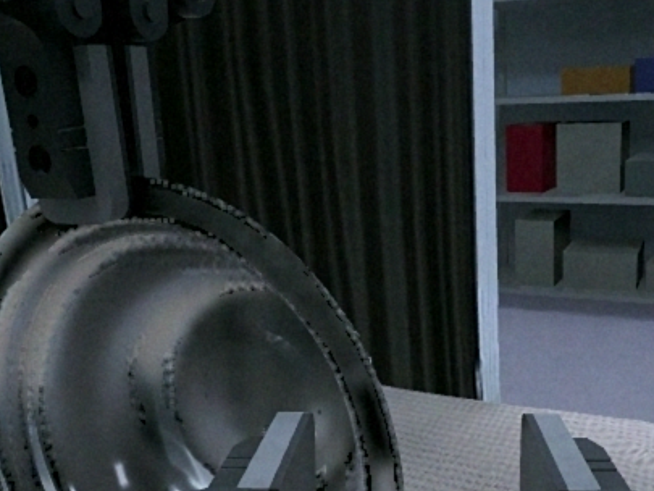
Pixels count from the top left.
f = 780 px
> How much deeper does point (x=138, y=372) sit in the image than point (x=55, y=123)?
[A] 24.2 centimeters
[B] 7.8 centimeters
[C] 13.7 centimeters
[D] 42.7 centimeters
B
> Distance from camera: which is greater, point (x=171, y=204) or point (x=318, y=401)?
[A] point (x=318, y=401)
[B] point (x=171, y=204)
A
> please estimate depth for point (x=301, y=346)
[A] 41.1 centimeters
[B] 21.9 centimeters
B
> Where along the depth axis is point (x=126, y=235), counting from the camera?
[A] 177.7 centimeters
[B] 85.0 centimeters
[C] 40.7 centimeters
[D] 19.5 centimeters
D
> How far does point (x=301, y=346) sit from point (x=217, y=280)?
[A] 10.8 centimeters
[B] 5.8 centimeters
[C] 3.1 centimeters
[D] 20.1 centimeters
C
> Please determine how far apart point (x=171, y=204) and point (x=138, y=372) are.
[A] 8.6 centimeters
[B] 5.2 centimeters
A
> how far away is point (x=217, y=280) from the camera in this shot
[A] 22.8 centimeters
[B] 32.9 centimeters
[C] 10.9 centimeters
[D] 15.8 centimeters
A
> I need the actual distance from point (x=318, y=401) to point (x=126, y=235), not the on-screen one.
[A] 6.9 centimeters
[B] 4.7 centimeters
A
